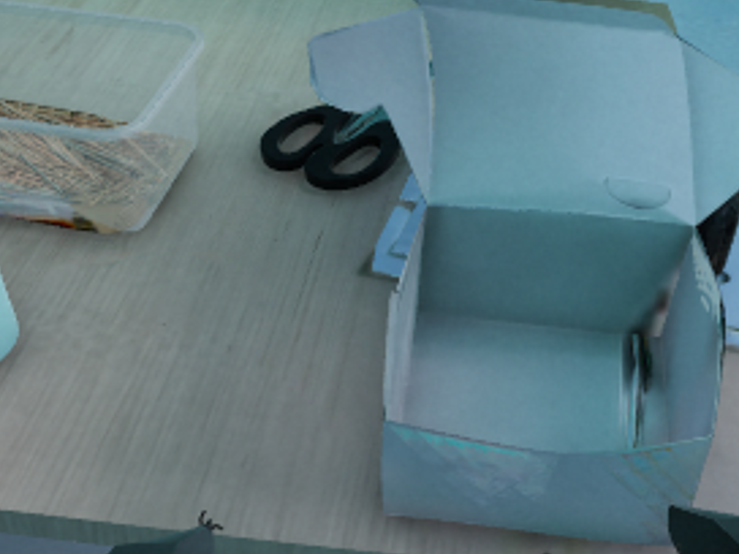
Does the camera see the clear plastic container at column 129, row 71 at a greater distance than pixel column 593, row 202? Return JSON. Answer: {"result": true}
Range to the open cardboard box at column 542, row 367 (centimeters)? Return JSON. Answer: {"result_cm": 46.2}
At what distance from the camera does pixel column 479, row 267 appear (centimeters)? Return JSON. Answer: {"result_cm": 46.6}
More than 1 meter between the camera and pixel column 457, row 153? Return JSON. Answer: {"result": false}
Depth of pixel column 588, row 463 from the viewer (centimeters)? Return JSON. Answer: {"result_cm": 34.4}
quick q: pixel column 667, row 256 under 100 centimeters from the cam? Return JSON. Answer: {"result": true}
